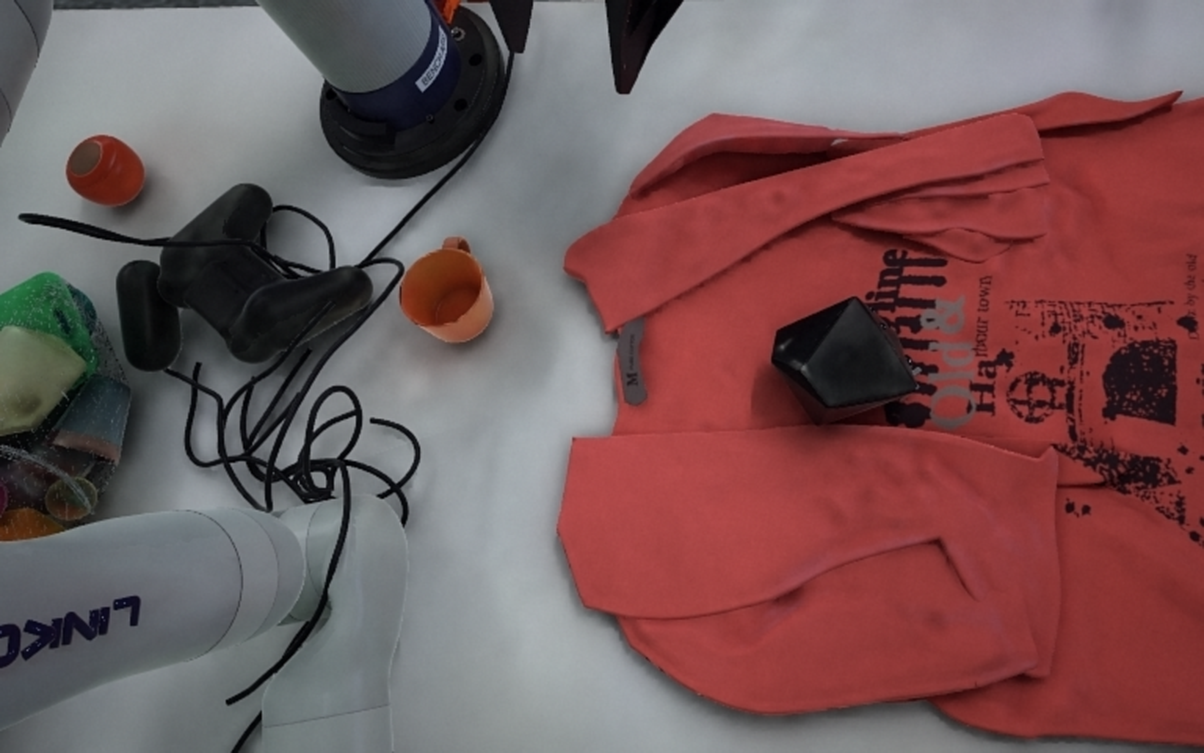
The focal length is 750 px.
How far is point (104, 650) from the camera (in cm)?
27.8
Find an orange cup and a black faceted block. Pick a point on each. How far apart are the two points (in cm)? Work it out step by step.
Orange cup: pixel (439, 297), depth ≈ 54.3 cm
Black faceted block: pixel (859, 366), depth ≈ 41.1 cm
Difference in the image plane ≈ 26.3 cm
Depth difference = 54.3 − 41.1 = 13.2 cm
Total distance = √(difference in the image plane² + depth difference²) = √(26.3² + 13.2²) = 29.4 cm
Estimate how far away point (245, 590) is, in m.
0.356
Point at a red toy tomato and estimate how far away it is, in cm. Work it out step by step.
Location: (105, 170)
Edge pixels: (91, 202), (121, 141)
Size in the image = √((121 − 91)² + (202 − 141)²) = 68 px
Actual size ≈ 5.7 cm
Depth = focal length × actual size / size in the image = 750 × 5.7 / 68 = 62.9 cm
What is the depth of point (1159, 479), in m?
0.402
